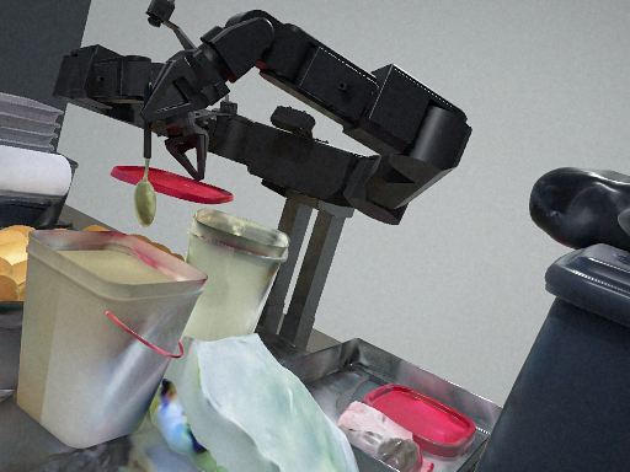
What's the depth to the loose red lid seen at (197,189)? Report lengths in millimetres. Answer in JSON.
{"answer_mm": 1058}
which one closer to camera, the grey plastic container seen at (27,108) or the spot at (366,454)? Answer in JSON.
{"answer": "spot at (366,454)"}
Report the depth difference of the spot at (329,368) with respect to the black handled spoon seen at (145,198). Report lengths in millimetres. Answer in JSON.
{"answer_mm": 327}
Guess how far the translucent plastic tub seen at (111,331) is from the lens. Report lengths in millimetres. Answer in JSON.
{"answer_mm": 661}
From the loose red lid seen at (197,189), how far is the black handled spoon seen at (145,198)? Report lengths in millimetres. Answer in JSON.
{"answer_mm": 242}
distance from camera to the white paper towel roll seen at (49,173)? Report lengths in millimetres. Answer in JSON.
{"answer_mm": 1375}
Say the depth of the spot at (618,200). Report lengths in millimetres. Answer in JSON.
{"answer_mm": 822}
